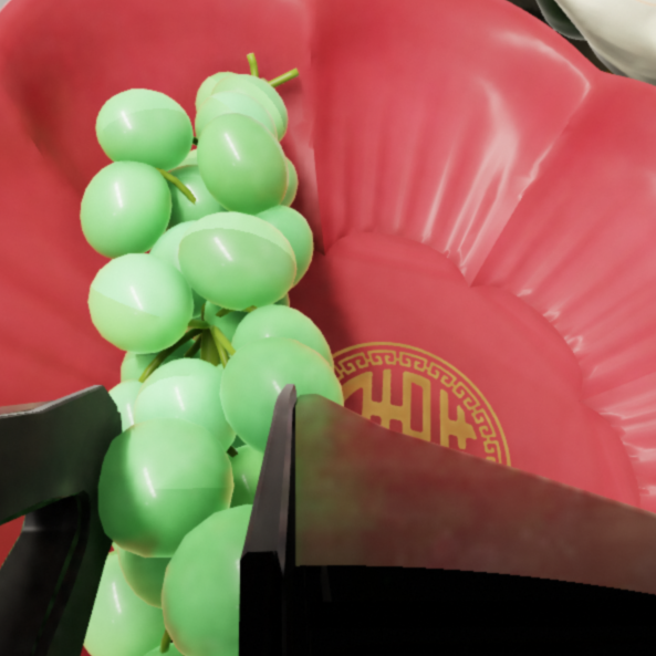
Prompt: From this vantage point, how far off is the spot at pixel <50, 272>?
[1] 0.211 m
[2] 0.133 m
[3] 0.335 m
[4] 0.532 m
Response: [2]

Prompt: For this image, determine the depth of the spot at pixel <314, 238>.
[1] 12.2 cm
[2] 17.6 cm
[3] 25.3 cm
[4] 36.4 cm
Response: [2]

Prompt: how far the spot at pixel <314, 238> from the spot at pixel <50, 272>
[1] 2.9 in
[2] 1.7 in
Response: [1]

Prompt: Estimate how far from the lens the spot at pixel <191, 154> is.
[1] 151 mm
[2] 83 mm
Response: [1]

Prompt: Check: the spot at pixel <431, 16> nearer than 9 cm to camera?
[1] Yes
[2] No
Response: [2]

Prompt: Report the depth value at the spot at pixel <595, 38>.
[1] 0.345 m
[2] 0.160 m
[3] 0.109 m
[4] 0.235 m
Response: [4]

